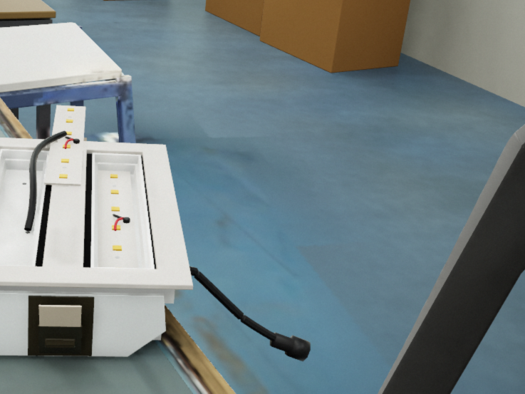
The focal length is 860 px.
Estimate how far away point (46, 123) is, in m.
2.17
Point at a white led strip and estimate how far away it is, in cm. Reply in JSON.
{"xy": [68, 173], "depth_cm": 42.9}
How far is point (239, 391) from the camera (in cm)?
163.9
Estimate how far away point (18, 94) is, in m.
1.48
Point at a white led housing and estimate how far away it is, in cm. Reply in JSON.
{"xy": [11, 283], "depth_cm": 33.4}
